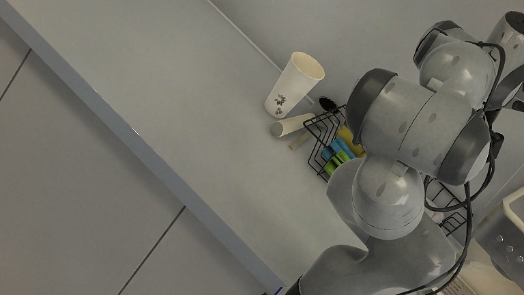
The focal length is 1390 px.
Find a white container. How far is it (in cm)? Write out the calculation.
Location: (285, 100)
Edge pixels: (265, 107), (314, 59)
Size in pixels = sqrt((314 - 265)^2 + (107 - 59)^2) = 69 px
True size: about 14.9 cm
Distance from the camera = focal length * true size / size in pixels = 1390 * 14.9 / 69 = 300.2 cm
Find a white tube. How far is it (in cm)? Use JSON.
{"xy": [282, 127], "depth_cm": 293.8}
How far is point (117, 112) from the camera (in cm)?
270.0
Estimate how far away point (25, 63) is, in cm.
282.3
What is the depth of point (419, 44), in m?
2.275
